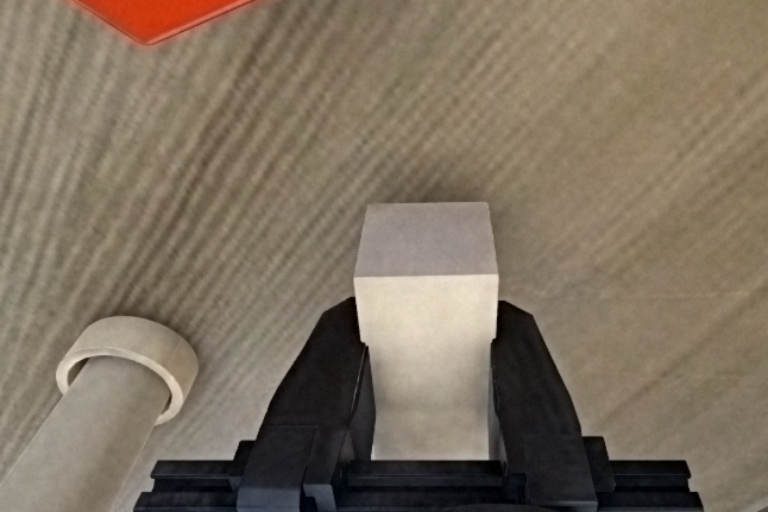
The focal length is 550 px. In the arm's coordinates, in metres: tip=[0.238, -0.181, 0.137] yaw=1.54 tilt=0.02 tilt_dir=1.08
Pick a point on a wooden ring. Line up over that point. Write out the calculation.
Wooden ring: pixel (127, 340)
Going straight down, the gripper lands at: (434, 224)
Gap right in the image ~ -0.106 m
Gap up in the image ~ -0.039 m
Image right, in the arm's axes = (cos(yaw), sin(yaw)) = (cos(1.54), sin(1.54)) = (0.031, 1.000)
Image up, in the arm's axes = (-sin(yaw), cos(yaw)) = (-1.000, 0.031)
Move = gap right * image right + gap up * image up = -0.106 * (0.031, 1.000) + (-0.039) * (-1.000, 0.031) = (0.036, -0.107) m
Target = tip + move = (0.238, -0.181) + (0.036, -0.107) = (0.274, -0.288) m
Length of the move = sqrt(0.036**2 + (-0.107)**2) = 0.113 m
Lined up before the move (within 0.02 m)? 0.113 >= 0.02, so no
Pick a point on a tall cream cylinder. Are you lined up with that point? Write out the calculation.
Tall cream cylinder: pixel (131, 396)
Going straight down, the gripper lands at: (434, 224)
Gap right in the image ~ -0.100 m
Gap up in the image ~ -0.049 m
Image right, in the arm's axes = (cos(yaw), sin(yaw)) = (cos(1.54), sin(1.54)) = (0.031, 1.000)
Image up, in the arm's axes = (-sin(yaw), cos(yaw)) = (-1.000, 0.031)
Move = gap right * image right + gap up * image up = -0.100 * (0.031, 1.000) + (-0.049) * (-1.000, 0.031) = (0.046, -0.102) m
Target = tip + move = (0.238, -0.181) + (0.046, -0.102) = (0.284, -0.283) m
Length of the move = sqrt(0.046**2 + (-0.102)**2) = 0.112 m
Lined up (within 0.02 m)? 0.112 >= 0.02, so no
